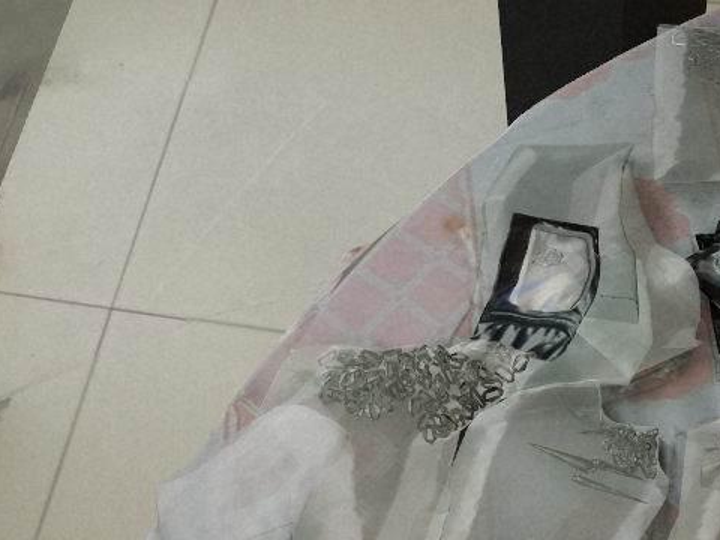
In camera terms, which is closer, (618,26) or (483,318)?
(483,318)

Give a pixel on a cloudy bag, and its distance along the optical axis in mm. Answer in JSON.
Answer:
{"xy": [666, 294], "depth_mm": 755}

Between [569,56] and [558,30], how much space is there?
3.0 cm

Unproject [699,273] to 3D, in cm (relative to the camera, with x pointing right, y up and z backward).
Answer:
(19.5, -0.2, -75.6)

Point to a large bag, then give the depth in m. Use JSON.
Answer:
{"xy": [584, 185], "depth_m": 0.792}

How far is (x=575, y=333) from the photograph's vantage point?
0.739 m

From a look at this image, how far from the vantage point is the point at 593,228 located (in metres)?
0.773

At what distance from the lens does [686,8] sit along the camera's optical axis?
1219 millimetres

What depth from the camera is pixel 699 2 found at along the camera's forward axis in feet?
4.062

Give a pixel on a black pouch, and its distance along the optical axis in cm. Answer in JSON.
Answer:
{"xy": [519, 317], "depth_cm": 75.2}

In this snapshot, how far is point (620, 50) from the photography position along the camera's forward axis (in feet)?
3.789

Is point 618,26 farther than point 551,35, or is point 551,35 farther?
point 551,35

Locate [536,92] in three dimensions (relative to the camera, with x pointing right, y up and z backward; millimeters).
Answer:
(175, 176, -1307)

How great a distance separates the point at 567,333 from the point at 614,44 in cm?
49.0

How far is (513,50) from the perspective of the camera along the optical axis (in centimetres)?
127.9

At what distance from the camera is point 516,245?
779 millimetres

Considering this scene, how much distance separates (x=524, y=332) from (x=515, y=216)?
0.081 m

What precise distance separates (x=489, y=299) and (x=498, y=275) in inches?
0.65

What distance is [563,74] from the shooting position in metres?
1.248

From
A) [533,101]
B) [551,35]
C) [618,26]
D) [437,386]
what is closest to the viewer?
[437,386]
